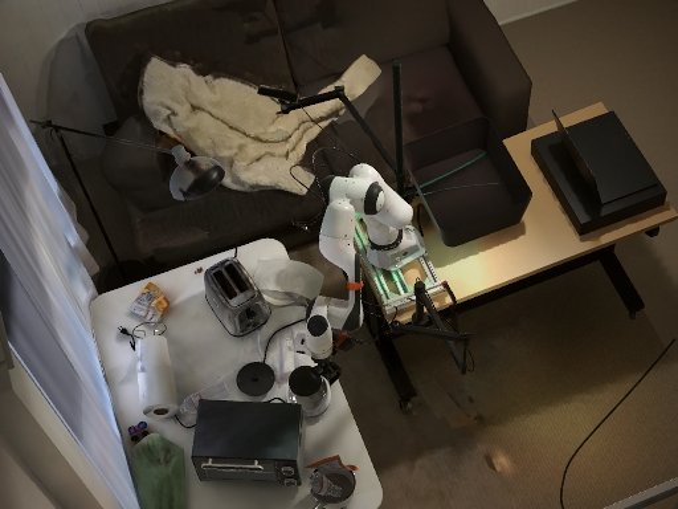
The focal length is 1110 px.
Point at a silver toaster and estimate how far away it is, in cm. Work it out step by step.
Pixel: (227, 289)
Opposite edges: (214, 264), (254, 330)
Size in the image = √((254 − 214)² + (330 − 264)²) = 77 px
Actual size ≈ 28.6 cm
Depth = focal length × actual size / size in the image = 1110 × 28.6 / 77 = 412.3 cm
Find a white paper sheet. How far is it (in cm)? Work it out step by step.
Pixel: (290, 281)
Opposite edges: (255, 270), (322, 284)
Size in the image = √((322 − 255)² + (284 − 270)²) = 68 px
Actual size ≈ 26.5 cm
Depth = focal length × actual size / size in the image = 1110 × 26.5 / 68 = 432.6 cm
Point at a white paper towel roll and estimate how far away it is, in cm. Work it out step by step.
Pixel: (154, 395)
Opposite edges: (149, 336), (161, 418)
Size in the image = √((161 − 149)² + (418 − 336)²) = 83 px
Actual size ≈ 30.2 cm
Depth = focal length × actual size / size in the image = 1110 × 30.2 / 83 = 403.9 cm
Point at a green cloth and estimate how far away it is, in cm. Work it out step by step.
Pixel: (164, 467)
Opposite edges: (134, 471), (185, 471)
Size in the image = 185 − 134 = 51 px
Actual size ≈ 17.9 cm
Depth = focal length × actual size / size in the image = 1110 × 17.9 / 51 = 389.6 cm
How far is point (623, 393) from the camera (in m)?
4.754
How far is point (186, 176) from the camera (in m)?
3.828
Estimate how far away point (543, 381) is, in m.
4.806
